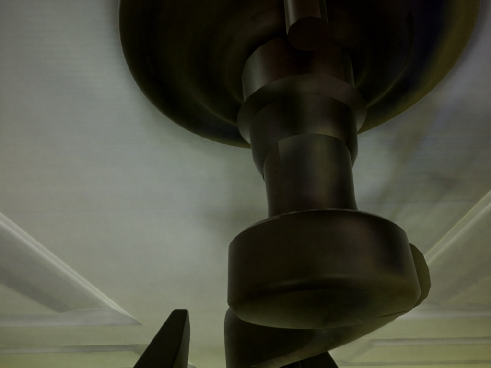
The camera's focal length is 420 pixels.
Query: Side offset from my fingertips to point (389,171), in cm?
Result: Just about 4.7cm right.
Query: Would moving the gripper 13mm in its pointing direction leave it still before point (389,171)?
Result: Yes
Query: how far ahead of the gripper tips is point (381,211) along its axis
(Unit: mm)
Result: 44mm from the fingertips.
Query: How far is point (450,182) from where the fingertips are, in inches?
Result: Looks like 3.2in.
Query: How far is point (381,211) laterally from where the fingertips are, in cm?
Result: My estimate is 5.3cm right.
